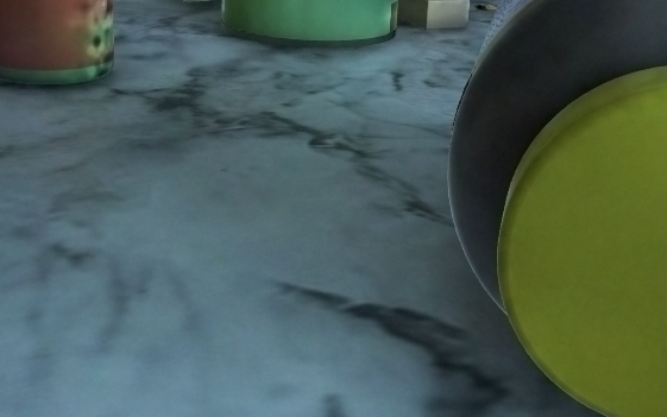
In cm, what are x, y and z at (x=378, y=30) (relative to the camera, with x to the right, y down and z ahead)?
(2.1, -8.1, 44.5)

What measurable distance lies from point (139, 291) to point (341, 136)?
0.122 meters

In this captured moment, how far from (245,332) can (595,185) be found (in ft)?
0.288

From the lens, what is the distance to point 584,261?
0.142 meters

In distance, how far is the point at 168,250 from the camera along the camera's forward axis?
23.4cm

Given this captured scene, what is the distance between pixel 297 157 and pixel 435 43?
0.590 feet

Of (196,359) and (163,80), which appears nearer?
(196,359)

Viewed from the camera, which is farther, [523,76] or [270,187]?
[270,187]

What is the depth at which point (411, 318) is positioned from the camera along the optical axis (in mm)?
207

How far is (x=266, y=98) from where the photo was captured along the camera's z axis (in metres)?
0.358

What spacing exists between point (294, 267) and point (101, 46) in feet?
0.559

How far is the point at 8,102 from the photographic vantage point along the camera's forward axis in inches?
13.27

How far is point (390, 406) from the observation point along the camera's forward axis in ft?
0.581

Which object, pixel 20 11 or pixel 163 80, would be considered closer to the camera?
pixel 20 11

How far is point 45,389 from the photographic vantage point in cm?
17.9

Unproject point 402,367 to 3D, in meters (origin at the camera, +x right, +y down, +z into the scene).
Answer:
(0.013, 0.030, 0.189)

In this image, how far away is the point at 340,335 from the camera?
0.656 feet
